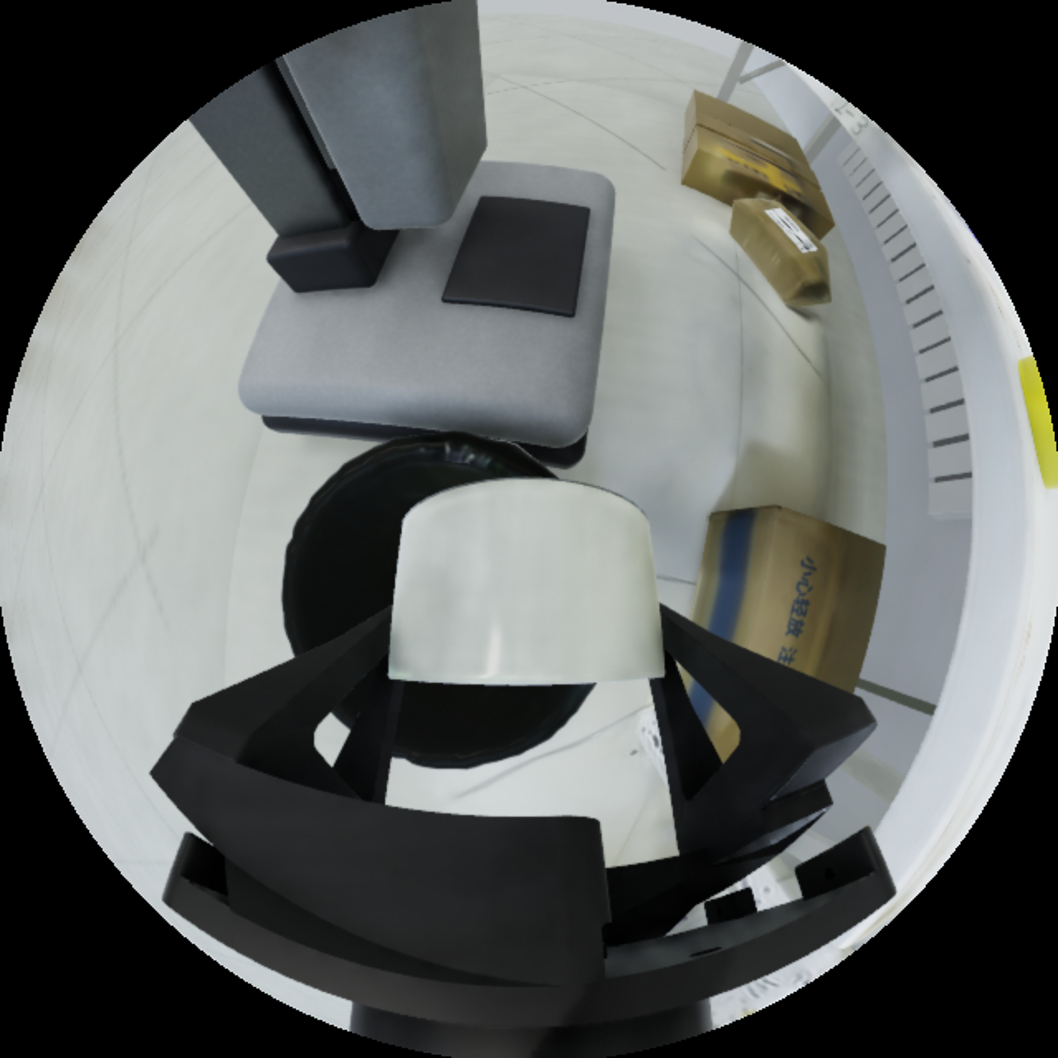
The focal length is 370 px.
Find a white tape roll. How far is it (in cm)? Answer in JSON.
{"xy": [566, 543], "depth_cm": 7.8}
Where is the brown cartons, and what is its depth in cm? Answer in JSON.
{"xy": [746, 179], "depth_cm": 46.9}
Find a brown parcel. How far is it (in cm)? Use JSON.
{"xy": [772, 237], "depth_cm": 46.9}
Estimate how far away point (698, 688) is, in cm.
45.5
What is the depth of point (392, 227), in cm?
24.1
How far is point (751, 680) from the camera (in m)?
0.057
